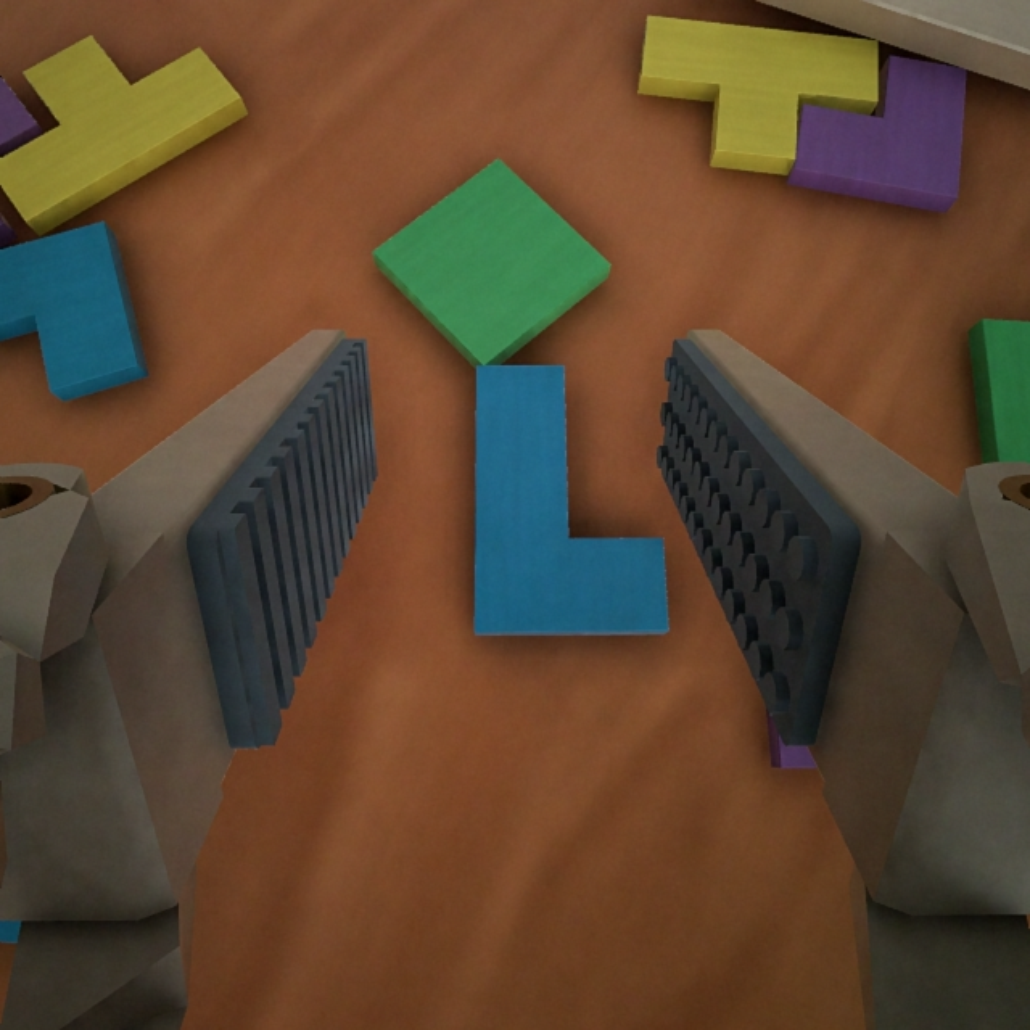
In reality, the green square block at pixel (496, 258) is 3.0 centimetres wide.
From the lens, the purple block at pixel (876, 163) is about 14.0 centimetres away.
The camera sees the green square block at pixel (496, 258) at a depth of 13.4 centimetres.
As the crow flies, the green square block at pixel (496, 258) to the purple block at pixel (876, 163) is 7.2 centimetres.
